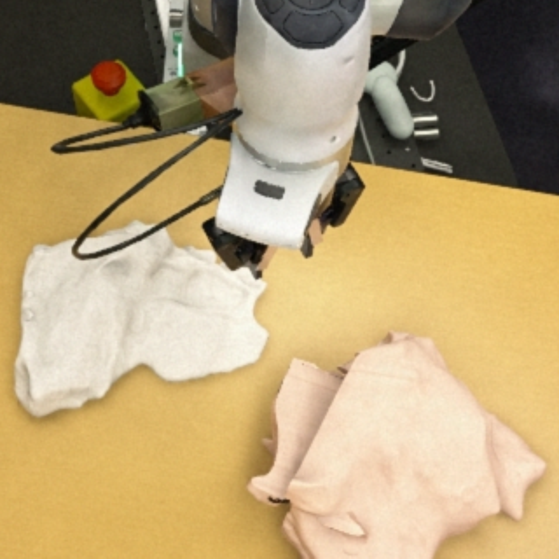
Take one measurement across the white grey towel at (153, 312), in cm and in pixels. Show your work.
True span ≈ 24.8 cm
Edges: (21, 333), (260, 296)
Span in pixels = sqrt((260 - 21)^2 + (333 - 296)^2) = 242 px
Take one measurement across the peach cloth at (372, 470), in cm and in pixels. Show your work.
True span ≈ 21.9 cm
Edges: (293, 544), (466, 384)
Span in pixels = sqrt((466 - 293)^2 + (544 - 384)^2) = 236 px
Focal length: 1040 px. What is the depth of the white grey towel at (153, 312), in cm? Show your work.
Distance from the camera = focal length * true span / span in pixels = 1040 * 24.8 / 242 = 106.6 cm
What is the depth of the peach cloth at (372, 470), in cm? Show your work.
Distance from the camera = focal length * true span / span in pixels = 1040 * 21.9 / 236 = 96.5 cm
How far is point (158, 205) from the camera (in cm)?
117.1
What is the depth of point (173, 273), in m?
1.099
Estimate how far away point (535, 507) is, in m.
1.013
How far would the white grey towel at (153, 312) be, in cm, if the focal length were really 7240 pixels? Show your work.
Distance from the camera = focal length * true span / span in pixels = 7240 * 24.8 / 242 = 742.0 cm
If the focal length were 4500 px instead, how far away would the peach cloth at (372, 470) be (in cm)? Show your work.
Distance from the camera = focal length * true span / span in pixels = 4500 * 21.9 / 236 = 417.6 cm
